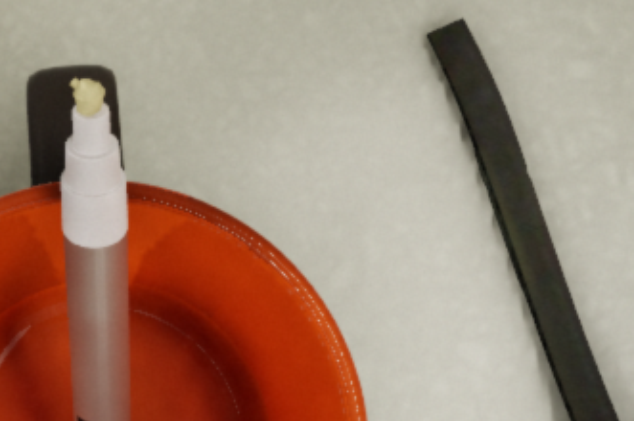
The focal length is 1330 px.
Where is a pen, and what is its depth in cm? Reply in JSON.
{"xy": [100, 257], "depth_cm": 21.2}
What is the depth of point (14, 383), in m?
0.292
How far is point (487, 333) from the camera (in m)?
0.301
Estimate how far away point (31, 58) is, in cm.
30.7
